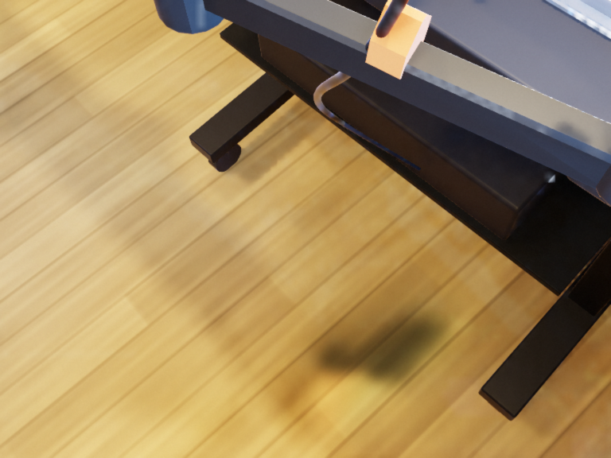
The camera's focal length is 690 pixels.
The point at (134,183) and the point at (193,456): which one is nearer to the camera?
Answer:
point at (193,456)
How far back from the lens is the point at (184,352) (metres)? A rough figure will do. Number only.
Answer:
1.3
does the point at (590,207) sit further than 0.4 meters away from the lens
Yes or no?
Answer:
yes
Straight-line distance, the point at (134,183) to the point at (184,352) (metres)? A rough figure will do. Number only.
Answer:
0.4
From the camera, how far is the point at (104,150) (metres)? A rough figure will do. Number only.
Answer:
1.5
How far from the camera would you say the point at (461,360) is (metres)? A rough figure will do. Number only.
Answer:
1.3
